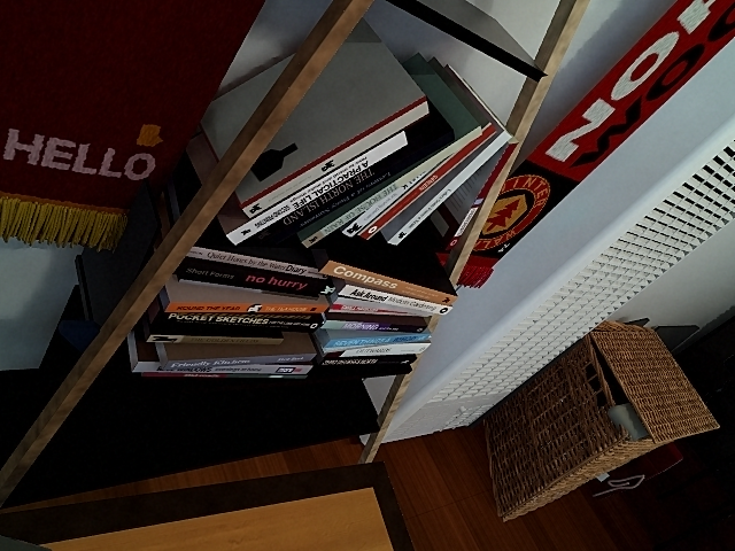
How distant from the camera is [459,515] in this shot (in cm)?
157.9

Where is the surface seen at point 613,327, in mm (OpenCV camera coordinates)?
(842, 179, 1928)

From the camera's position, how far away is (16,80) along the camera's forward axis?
0.456 m

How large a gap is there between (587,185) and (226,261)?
75.6 centimetres

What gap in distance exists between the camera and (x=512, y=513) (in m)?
1.651

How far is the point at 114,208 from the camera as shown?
23.51 inches

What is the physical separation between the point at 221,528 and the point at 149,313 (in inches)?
9.91

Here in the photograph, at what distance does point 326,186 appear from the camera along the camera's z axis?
571mm

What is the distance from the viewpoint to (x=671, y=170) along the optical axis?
0.991 meters

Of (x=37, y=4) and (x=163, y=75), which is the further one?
(x=163, y=75)

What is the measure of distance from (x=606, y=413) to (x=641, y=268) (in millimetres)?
431

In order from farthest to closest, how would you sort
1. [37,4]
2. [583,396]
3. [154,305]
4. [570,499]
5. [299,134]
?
1. [570,499]
2. [583,396]
3. [154,305]
4. [299,134]
5. [37,4]

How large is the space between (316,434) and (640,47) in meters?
0.841

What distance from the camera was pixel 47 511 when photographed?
1.488ft

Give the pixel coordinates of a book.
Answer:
(236, 222)

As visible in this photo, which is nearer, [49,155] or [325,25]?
[325,25]

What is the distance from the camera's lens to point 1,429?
77.9 cm

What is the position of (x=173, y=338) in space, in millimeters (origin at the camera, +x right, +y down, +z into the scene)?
(-222, 72, 648)
